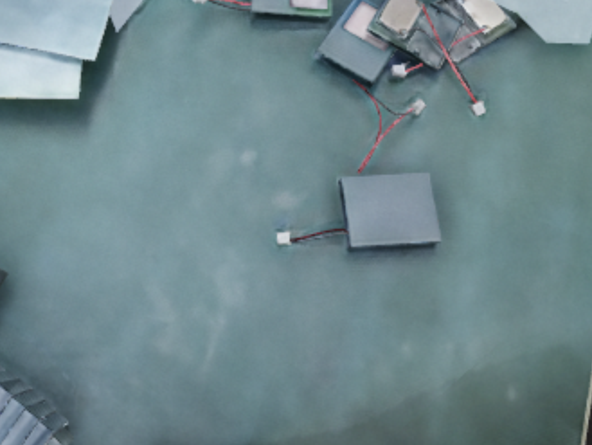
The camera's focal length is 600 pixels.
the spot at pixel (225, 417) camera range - 19.8 centimetres
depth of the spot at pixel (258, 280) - 20.9 centimetres
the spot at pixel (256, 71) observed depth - 22.5 centimetres
